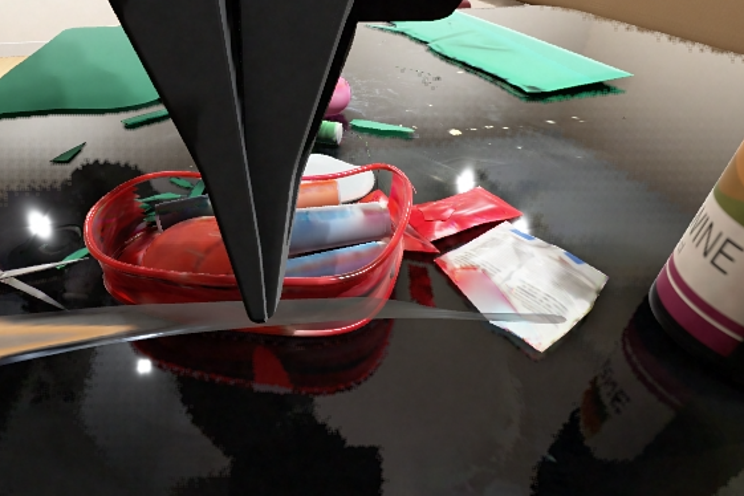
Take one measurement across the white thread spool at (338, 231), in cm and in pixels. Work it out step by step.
Real size ≈ 2.1 cm
Opposite edges: (334, 205), (341, 246)
Apparent size = √((341 − 334)² + (246 − 205)²) = 42 px
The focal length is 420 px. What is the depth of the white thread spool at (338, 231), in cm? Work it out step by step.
Depth = focal length × real size ÷ apparent size = 420 × 2.1 ÷ 42 = 21.0 cm
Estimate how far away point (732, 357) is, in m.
0.163
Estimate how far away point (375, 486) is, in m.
0.138
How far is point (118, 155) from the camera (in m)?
0.325
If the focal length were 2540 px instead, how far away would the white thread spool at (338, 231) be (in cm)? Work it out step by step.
Depth = focal length × real size ÷ apparent size = 2540 × 2.1 ÷ 42 = 127.0 cm
